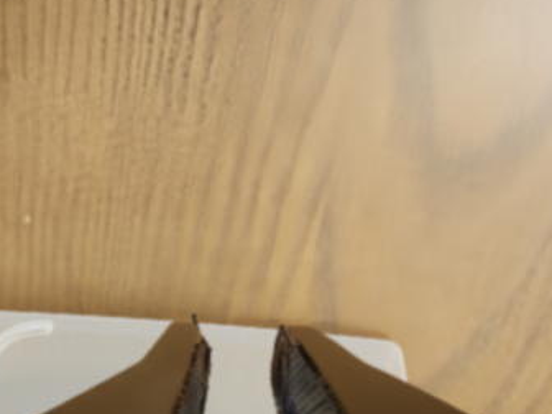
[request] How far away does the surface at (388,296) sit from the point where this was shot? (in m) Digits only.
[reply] 0.359
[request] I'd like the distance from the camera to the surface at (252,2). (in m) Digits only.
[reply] 0.294
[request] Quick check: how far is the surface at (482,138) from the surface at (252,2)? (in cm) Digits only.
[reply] 8.4
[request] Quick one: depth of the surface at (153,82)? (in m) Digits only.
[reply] 0.311
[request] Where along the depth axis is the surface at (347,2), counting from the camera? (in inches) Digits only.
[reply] 11.5
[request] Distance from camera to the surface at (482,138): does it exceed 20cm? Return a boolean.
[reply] true
